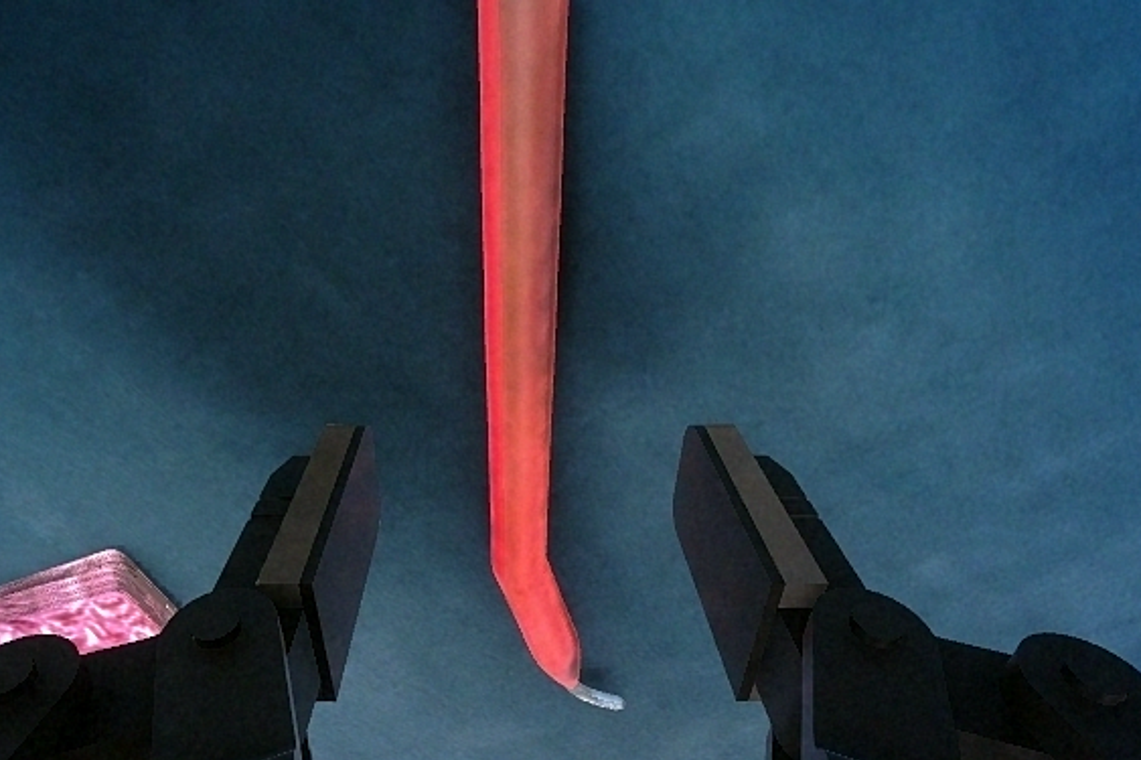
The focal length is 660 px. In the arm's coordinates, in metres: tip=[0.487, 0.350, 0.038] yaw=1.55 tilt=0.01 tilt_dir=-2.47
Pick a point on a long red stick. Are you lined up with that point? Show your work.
Long red stick: pixel (523, 47)
Spot straight below the gripper: (524, 415)
Gap right in the image ≈ -0.001 m
Gap up in the image ≈ 0.063 m
Image right, in the arm's axes = (cos(yaw), sin(yaw)) = (cos(1.55), sin(1.55)) = (0.021, 1.000)
Image up, in the arm's axes = (-sin(yaw), cos(yaw)) = (-1.000, 0.021)
Move = gap right × image right + gap up × image up = -0.001 × (0.021, 1.000) + 0.063 × (-1.000, 0.021) = (-0.063, 0.000) m
New position = tip + move = (0.487, 0.350) + (-0.063, 0.000) = (0.424, 0.350) m
Length of the move = √((-0.063)² + 0.000²) = 0.063 m
Lined up (within 0.02 m)? 0.063 ≥ 0.02, so no
